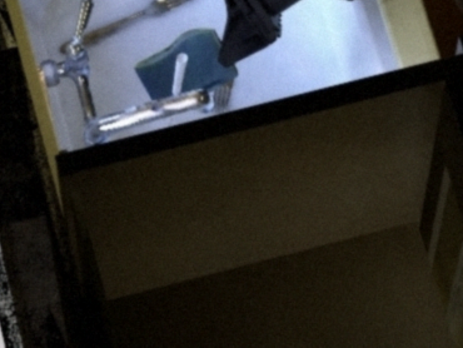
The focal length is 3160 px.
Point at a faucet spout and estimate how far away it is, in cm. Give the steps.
Location: (199, 102)
Opposite edges: (85, 132), (213, 97)
Size in the image = √((213 - 85)² + (132 - 97)²) = 133 px
True size ≈ 17.0 cm
Distance = focal length · true size / size in the image = 3160 · 17.0 / 133 = 403.9 cm
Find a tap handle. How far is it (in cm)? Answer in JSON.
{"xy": [78, 49], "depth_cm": 400.5}
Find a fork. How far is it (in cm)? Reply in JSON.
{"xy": [93, 35], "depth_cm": 439.0}
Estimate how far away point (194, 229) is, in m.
2.721
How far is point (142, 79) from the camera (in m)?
4.175
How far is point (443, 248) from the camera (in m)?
2.814
